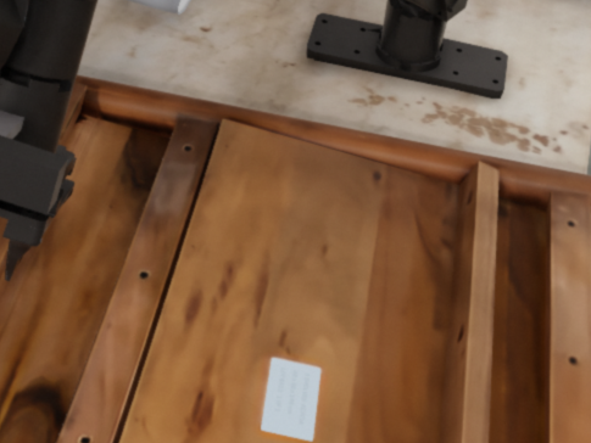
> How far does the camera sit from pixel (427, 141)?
Roughly 40.8 inches from the viewpoint.
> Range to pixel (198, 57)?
42.9 inches from the camera.
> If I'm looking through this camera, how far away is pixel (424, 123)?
The camera is 41.5 inches from pixel (424, 123).
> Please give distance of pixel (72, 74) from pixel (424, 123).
Straight line: 19.1 inches.
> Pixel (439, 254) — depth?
That's 35.1 inches.
